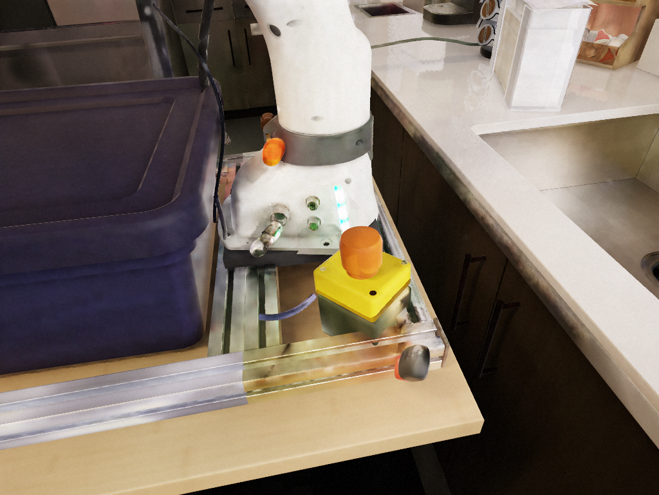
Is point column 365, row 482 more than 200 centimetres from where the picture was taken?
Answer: Nope.
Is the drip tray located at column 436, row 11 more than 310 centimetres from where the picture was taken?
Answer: Nope.
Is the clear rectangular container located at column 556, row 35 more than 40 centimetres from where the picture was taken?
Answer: Yep.
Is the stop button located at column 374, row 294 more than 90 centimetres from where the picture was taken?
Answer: Nope.
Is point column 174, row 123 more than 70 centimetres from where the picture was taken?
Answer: Nope.
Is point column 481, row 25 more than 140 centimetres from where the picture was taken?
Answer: Nope.
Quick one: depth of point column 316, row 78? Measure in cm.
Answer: 42.1
